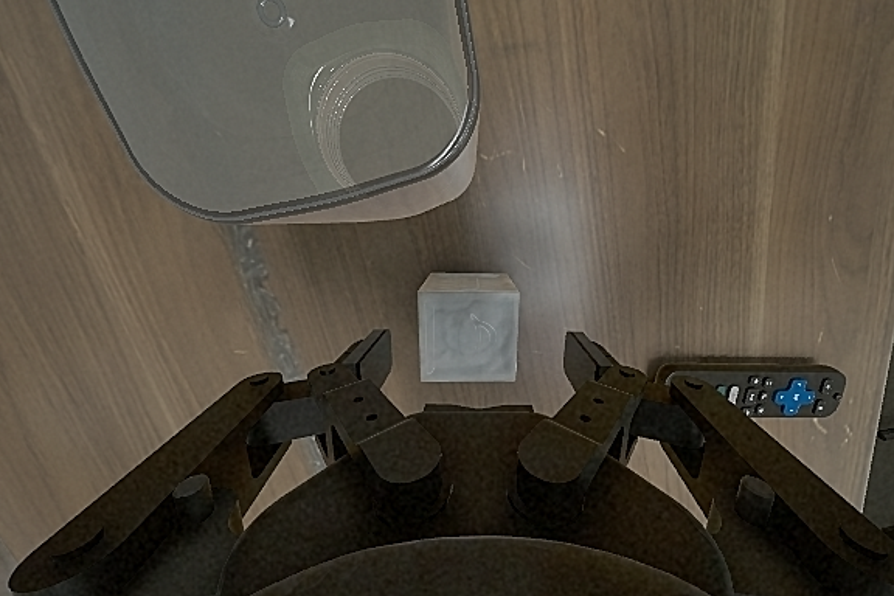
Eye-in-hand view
Along the tool axis, the white cube at pixel (x=483, y=315) sits beyond the tool tip by 1.1cm.
Along the tool axis, point (x=699, y=214) sits beyond the tool tip by 6.8cm.
Along the tool axis, point (x=34, y=393) sits beyond the tool tip by 5.4cm.
To face the white cube at pixel (x=483, y=315) head-on, the hand should translate 0.3cm to the right and 1.1cm up.
In image space, the end effector points at point (x=34, y=393) after moving down.
The left/right gap between the gripper fingers and point (x=34, y=393) measures 32.2cm to the left.
